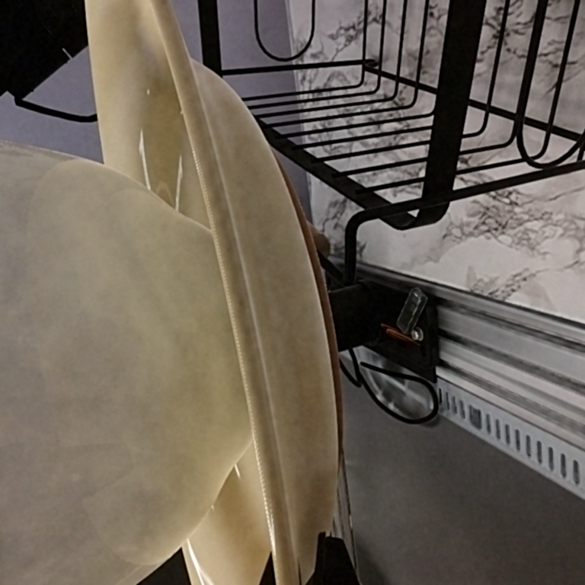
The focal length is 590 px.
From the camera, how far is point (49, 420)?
94mm

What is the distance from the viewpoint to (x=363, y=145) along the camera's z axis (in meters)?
0.576

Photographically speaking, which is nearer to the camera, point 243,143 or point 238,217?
point 238,217

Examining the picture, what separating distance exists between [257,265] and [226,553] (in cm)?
12.3

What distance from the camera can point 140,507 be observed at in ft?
0.351

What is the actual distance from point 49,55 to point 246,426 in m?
0.368

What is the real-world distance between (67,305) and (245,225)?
35 millimetres

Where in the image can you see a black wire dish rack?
[434,180]

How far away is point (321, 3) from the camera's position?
1.935ft

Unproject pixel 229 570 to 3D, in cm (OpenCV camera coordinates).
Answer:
(-1.8, 8.2, 17.2)

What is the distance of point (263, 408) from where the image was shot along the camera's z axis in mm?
62

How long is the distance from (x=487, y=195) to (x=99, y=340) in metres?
0.385

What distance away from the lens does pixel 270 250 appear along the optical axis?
9.5 centimetres

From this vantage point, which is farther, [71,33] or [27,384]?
[71,33]

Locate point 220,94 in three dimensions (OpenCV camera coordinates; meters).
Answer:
(-0.014, -0.038, 0.111)

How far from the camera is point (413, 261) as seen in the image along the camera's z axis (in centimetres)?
54.1

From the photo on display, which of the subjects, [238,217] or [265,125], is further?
[265,125]

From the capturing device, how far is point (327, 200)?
675 mm
